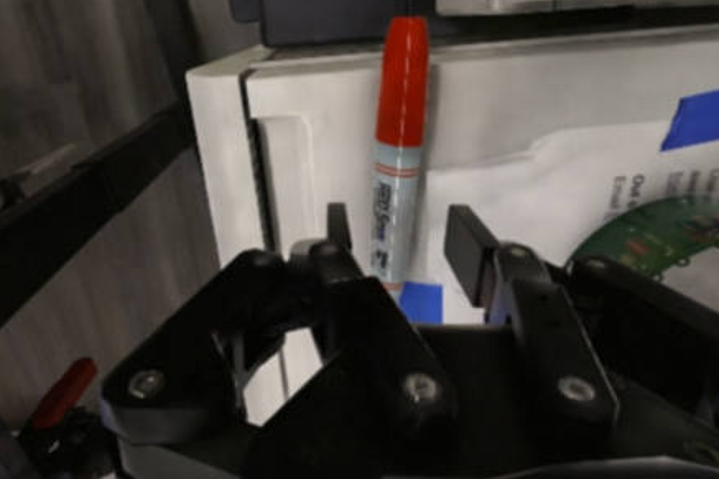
depth at the marker located at (394, 170) - 19.4cm
required vertical fingertip shift to the marker located at (394, 170), wrist frame - 1.3cm up
